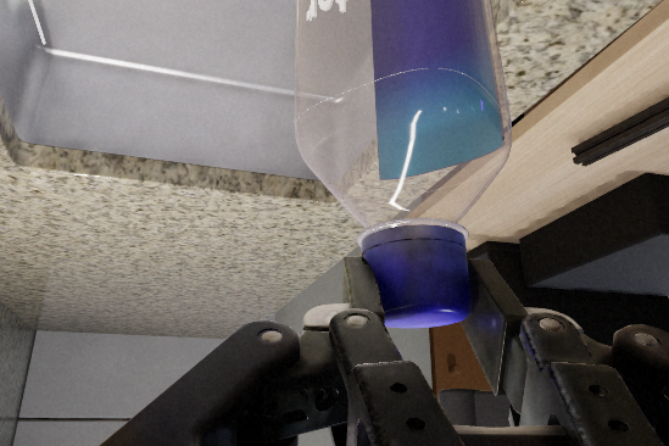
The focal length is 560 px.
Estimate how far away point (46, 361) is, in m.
1.74
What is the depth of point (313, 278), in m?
1.11
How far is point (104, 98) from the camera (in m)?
0.71
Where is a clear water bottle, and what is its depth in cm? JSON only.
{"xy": [408, 128], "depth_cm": 15.1}
